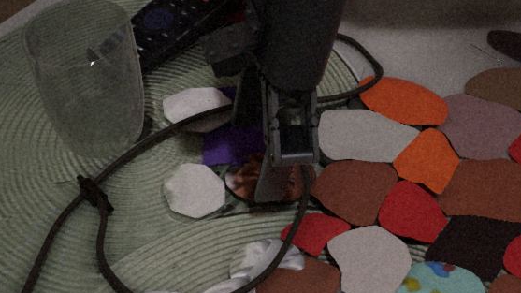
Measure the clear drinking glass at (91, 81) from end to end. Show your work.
Actual span ~ 13.0 cm
Edges: (64, 0), (116, 154)
Apparent span = sqrt((116 - 64)**2 + (154 - 0)**2) = 163 px
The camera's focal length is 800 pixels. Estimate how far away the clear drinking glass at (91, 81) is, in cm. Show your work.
Distance from the camera = focal length * actual span / apparent span = 800 * 13.0 / 163 = 63.8 cm
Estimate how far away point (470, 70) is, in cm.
72.6
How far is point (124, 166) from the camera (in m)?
0.657
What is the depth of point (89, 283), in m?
0.582
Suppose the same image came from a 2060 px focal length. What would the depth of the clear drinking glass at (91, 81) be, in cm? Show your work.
Distance from the camera = focal length * actual span / apparent span = 2060 * 13.0 / 163 = 164.3 cm
